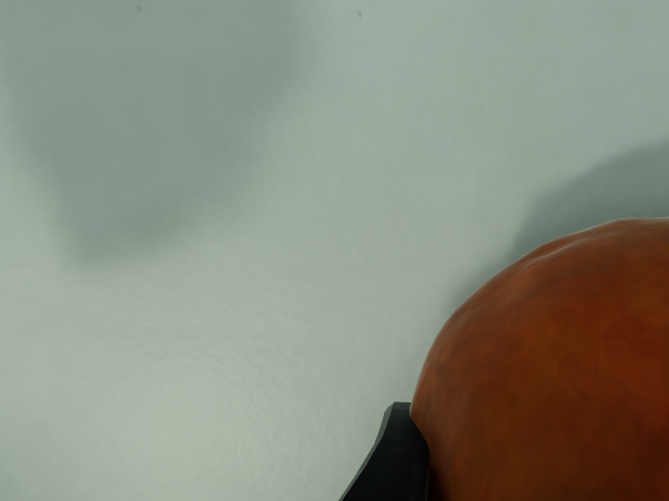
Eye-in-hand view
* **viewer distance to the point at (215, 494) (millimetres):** 156
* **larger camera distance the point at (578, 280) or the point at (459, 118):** point at (459, 118)
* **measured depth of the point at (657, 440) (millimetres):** 66
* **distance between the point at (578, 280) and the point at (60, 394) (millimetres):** 122
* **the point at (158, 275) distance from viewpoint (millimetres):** 155
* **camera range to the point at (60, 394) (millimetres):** 160
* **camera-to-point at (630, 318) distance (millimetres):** 76
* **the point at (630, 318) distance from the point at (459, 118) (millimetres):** 76
